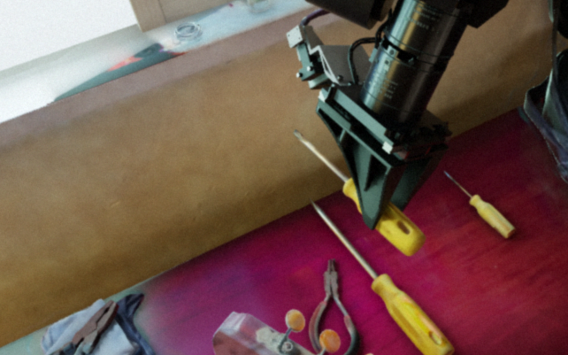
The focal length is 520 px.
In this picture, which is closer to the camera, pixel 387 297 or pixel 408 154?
pixel 408 154

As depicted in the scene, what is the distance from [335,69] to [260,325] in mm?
238

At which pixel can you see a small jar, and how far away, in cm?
[262,2], 58.7 cm

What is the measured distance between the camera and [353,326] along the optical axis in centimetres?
58.7

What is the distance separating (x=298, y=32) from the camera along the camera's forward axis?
1.583ft

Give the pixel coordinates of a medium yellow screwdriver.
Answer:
(395, 229)

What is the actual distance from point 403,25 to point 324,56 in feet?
0.32

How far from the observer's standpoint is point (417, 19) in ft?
1.24

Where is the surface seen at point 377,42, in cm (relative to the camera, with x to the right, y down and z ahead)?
(8.0, -11.6, 44.1)

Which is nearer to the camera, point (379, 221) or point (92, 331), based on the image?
point (379, 221)

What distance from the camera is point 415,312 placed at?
22.28 inches

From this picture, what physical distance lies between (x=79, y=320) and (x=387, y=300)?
0.36 meters

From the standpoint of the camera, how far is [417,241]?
0.44 meters

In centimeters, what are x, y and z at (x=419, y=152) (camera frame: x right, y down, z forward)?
(11.3, -2.1, 42.3)

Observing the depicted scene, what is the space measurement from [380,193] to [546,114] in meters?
0.41

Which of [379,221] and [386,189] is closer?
[386,189]

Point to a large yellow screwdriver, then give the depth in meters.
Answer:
[423,332], 0.550 meters

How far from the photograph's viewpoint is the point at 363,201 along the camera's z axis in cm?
46.4

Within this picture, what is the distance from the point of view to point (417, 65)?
39.3 cm

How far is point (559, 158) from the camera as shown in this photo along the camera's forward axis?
0.66 meters
